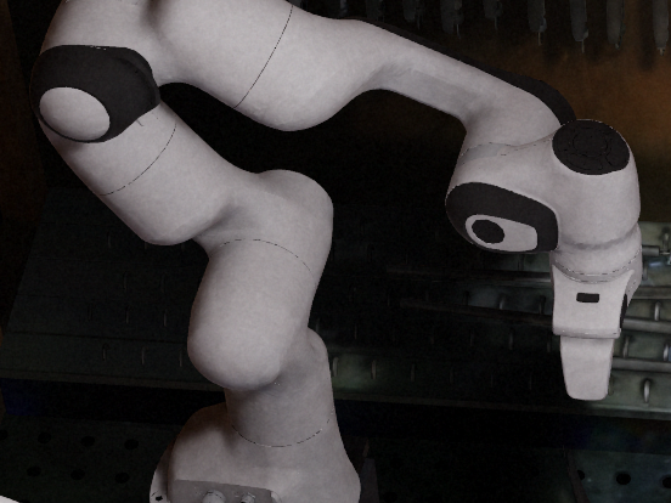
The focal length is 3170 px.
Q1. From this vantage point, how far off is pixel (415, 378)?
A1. About 3.56 m

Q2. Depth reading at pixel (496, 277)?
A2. About 3.65 m

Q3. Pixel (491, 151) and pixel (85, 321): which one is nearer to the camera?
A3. Pixel (491, 151)

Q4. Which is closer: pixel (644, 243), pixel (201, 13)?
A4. Pixel (201, 13)

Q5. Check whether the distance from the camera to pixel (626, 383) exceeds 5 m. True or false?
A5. False

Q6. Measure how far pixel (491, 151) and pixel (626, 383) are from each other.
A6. About 0.67 m

